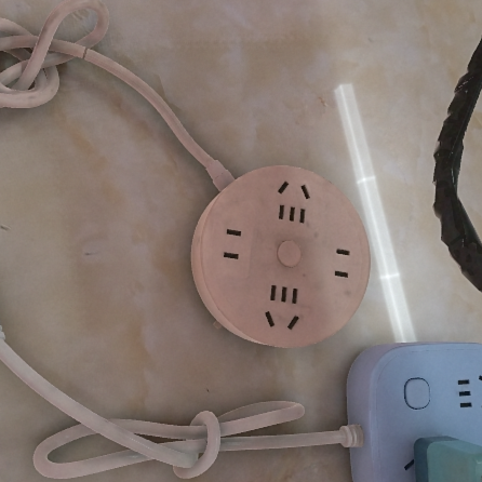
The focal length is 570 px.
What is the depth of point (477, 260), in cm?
17.9
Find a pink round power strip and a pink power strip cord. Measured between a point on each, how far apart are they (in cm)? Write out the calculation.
Pink round power strip: pixel (271, 244), depth ≈ 31.3 cm
Pink power strip cord: pixel (206, 160), depth ≈ 32.5 cm
Gap in the image plane ≈ 6.0 cm
Depth gap = 32.5 - 31.3 = 1.2 cm
Distance = √(gap in the image plane² + depth gap²) = √(6.0² + 1.2²) = 6.1 cm
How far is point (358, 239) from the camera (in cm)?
32.7
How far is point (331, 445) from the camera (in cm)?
33.2
